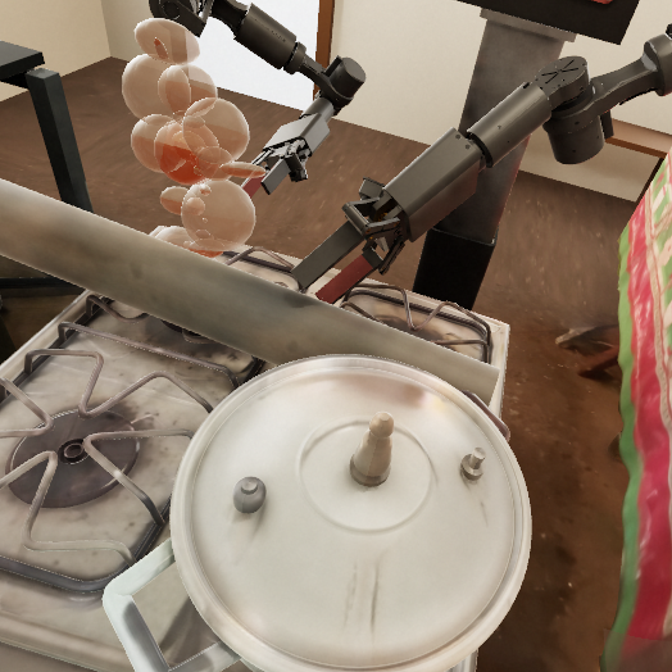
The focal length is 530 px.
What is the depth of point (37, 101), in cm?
139.0
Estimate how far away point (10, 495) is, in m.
0.46
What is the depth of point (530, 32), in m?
0.90
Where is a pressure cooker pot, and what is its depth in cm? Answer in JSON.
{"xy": [145, 650], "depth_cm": 28.4}
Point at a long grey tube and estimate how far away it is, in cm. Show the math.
Location: (86, 243)
Endpoints: (207, 337), (234, 267)
Size in the image = √((234 - 207)² + (337 - 267)²) = 75 px
True size ≈ 7.8 cm
Distance from the camera = focal length · true size / size in the image = 530 · 7.8 / 75 = 55.1 cm
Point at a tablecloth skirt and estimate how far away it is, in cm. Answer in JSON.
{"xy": [643, 293], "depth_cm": 155.0}
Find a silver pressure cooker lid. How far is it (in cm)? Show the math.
Location: (409, 561)
Endpoints: (170, 523), (530, 523)
Size in the image = 530 - 170 = 360 px
True size ≈ 23.8 cm
Distance from the camera = focal length · true size / size in the image = 530 · 23.8 / 360 = 35.0 cm
